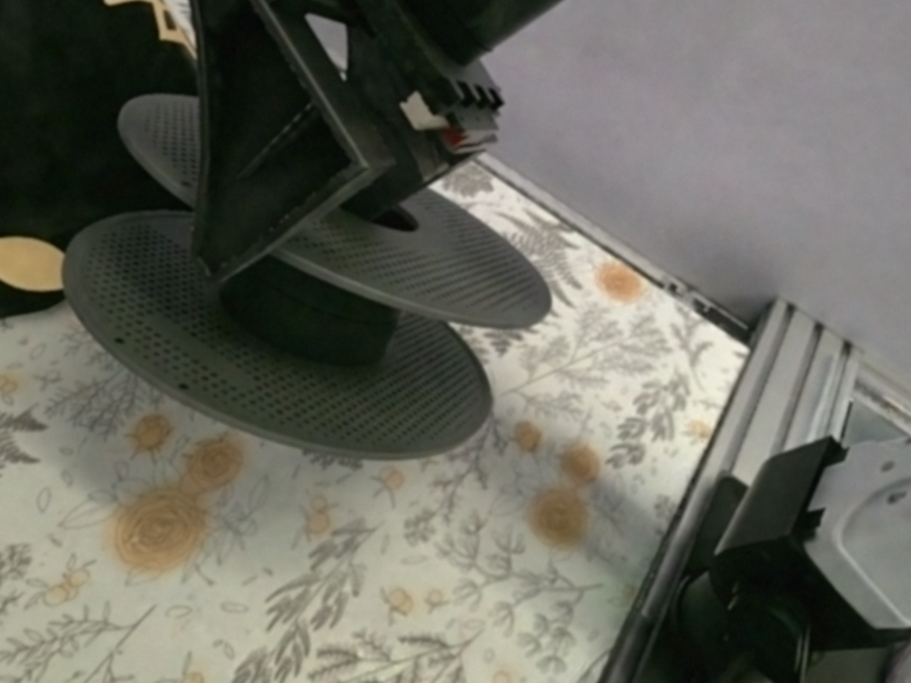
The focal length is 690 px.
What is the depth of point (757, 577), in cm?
31.3
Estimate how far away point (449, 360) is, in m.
0.375
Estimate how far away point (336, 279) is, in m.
0.230
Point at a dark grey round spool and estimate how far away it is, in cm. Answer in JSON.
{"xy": [337, 370], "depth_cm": 30.7}
